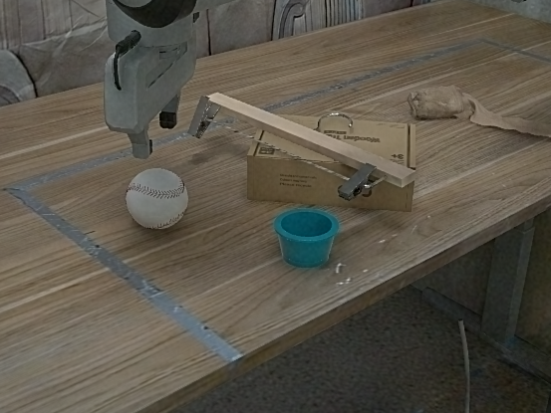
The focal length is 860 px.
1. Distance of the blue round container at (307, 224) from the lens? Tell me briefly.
Roughly 101cm.
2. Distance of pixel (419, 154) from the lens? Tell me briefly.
Roughly 125cm.
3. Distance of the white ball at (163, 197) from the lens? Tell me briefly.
Roughly 101cm.
